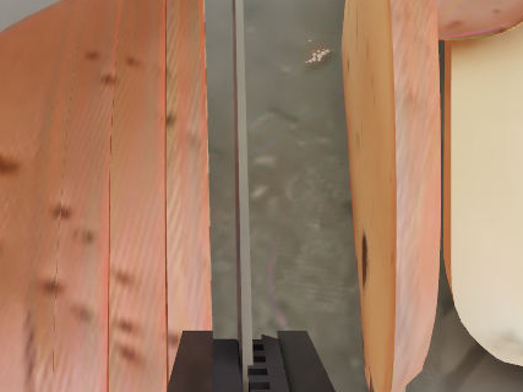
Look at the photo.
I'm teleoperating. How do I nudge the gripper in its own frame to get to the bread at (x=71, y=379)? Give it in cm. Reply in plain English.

It's 2.6 centimeters left, 1.3 centimeters down and 3.6 centimeters forward.

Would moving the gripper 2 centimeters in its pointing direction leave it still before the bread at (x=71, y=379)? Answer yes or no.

yes

